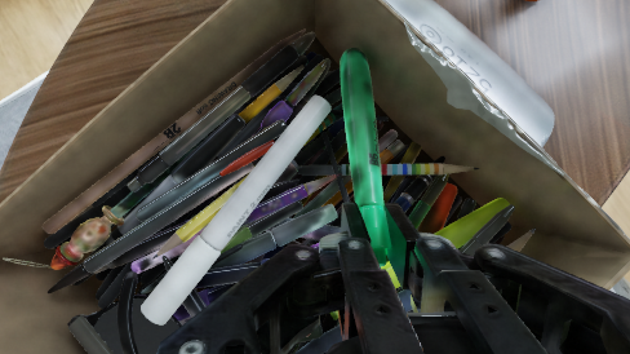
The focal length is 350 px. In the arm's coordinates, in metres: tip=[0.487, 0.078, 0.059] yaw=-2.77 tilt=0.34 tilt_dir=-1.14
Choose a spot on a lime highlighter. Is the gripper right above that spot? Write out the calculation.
Lime highlighter: at (456, 230)
Going straight down, the gripper lands at: (352, 211)
Gap right in the picture ≈ 0.056 m
Gap up in the picture ≈ -0.009 m
Picture right, in the arm's axes = (cos(yaw), sin(yaw)) = (cos(-2.77), sin(-2.77)) = (-0.932, -0.363)
Picture up, in the arm's axes = (-sin(yaw), cos(yaw)) = (0.363, -0.932)
Move = gap right * picture right + gap up * picture up = 0.056 * (-0.932, -0.363) + (-0.009) * (0.363, -0.932) = (-0.055, -0.012) m
Goal = tip + move = (0.487, 0.078) + (-0.055, -0.012) = (0.432, 0.066) m
Distance to move = sqrt((-0.055)^2 + (-0.012)^2) = 0.056 m
Lined up (within 0.02 m)? 0.056 >= 0.02, so no
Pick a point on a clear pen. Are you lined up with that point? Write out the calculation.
Clear pen: at (198, 128)
Going straight down, the gripper lands at: (352, 211)
Gap right in the picture ≈ -0.091 m
Gap up in the picture ≈ 0.050 m
Picture right, in the arm's axes = (cos(yaw), sin(yaw)) = (cos(-2.77), sin(-2.77)) = (-0.932, -0.363)
Picture up, in the arm's axes = (-sin(yaw), cos(yaw)) = (0.363, -0.932)
Move = gap right * picture right + gap up * picture up = -0.091 * (-0.932, -0.363) + 0.050 * (0.363, -0.932) = (0.103, -0.014) m
Goal = tip + move = (0.487, 0.078) + (0.103, -0.014) = (0.590, 0.064) m
Distance to move = sqrt(0.103^2 + (-0.014)^2) = 0.104 m
Lined up (within 0.02 m)? 0.104 >= 0.02, so no
